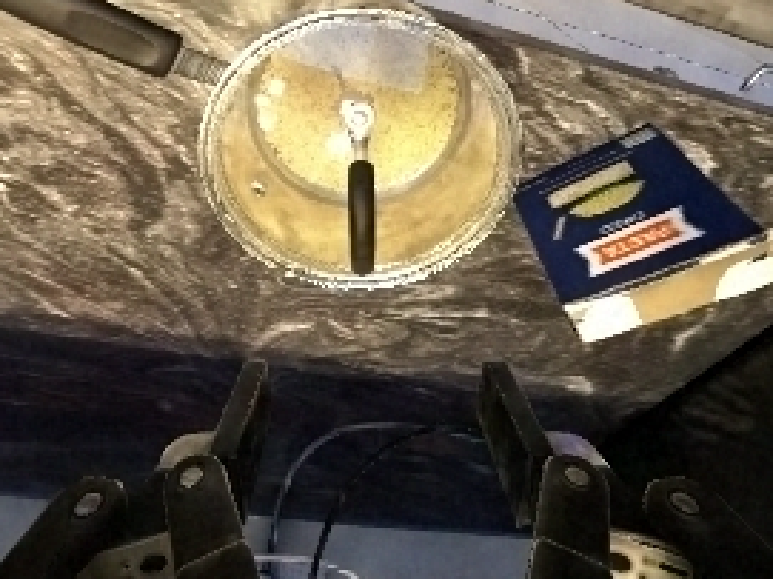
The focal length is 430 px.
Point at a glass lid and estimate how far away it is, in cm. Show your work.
Position in the image: (315, 129)
Opposite edges: (208, 149), (512, 149)
Size in the image = 512 - 208 = 304 px
Actual size ≈ 16.1 cm
Depth = focal length × actual size / size in the image = 430 × 16.1 / 304 = 22.8 cm
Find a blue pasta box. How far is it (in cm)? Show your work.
Position in the image: (580, 218)
Opposite edges: (610, 143), (687, 311)
Size in the image = √((687 - 610)² + (311 - 143)²) = 185 px
Actual size ≈ 13.4 cm
Depth = focal length × actual size / size in the image = 430 × 13.4 / 185 = 31.1 cm
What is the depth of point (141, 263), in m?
0.419
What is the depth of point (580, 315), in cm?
26.9
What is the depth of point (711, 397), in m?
0.518
